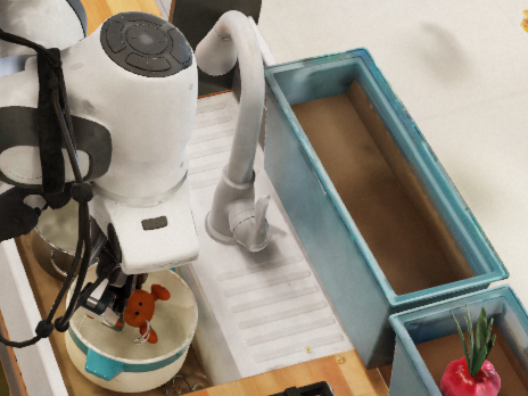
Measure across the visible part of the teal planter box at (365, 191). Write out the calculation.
Actual size ≈ 14.5 cm
Endpoints: (297, 234), (433, 150)
Size in pixels = √((433 − 297)² + (234 − 150)²) = 160 px
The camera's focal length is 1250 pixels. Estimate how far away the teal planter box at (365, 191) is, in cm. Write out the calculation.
Depth = focal length × actual size ÷ size in pixels = 1250 × 14.5 ÷ 160 = 113.3 cm
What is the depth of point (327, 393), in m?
1.061
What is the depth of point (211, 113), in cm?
127.9
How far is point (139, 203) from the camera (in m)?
1.003
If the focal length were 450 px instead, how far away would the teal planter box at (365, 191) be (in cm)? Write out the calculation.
Depth = focal length × actual size ÷ size in pixels = 450 × 14.5 ÷ 160 = 40.8 cm
